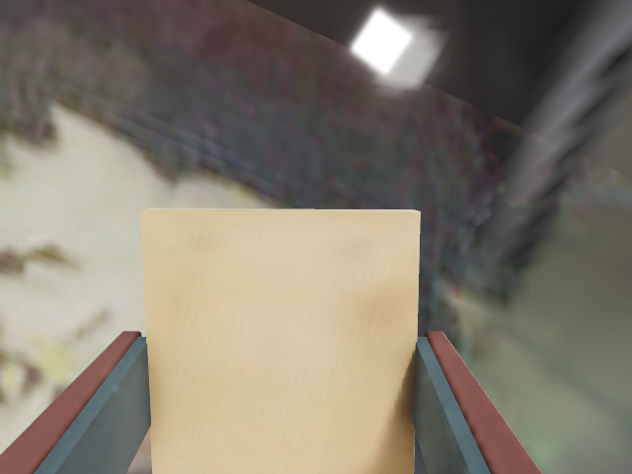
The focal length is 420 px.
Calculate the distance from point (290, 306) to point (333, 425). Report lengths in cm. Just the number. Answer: 3
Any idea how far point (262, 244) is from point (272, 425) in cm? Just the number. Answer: 4
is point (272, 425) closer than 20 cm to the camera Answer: yep
